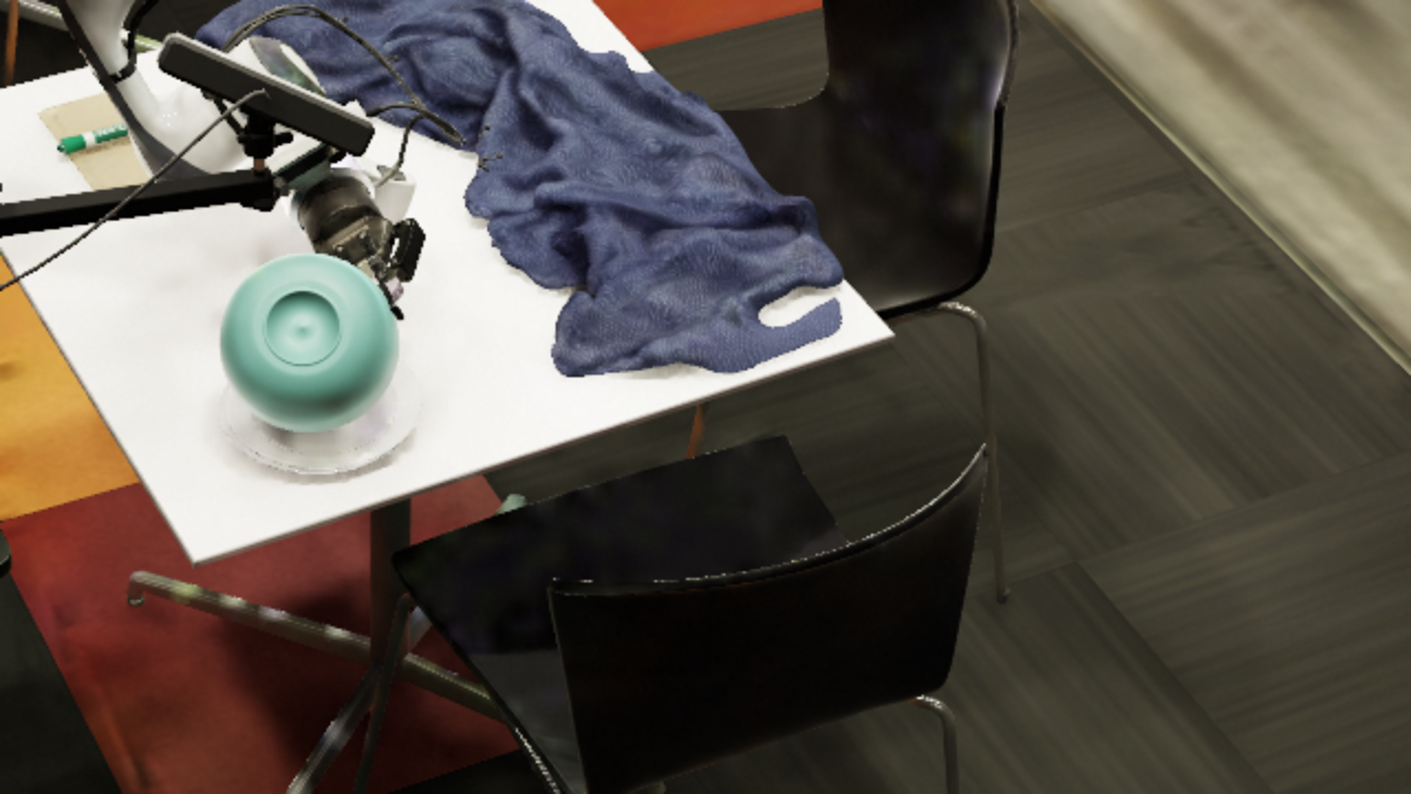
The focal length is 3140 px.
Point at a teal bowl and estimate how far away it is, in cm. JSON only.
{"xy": [281, 318], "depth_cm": 288.3}
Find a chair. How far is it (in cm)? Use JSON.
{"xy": [587, 653], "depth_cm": 284.2}
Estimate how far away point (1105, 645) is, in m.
3.88
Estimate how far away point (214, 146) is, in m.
3.03
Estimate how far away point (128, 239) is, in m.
3.19
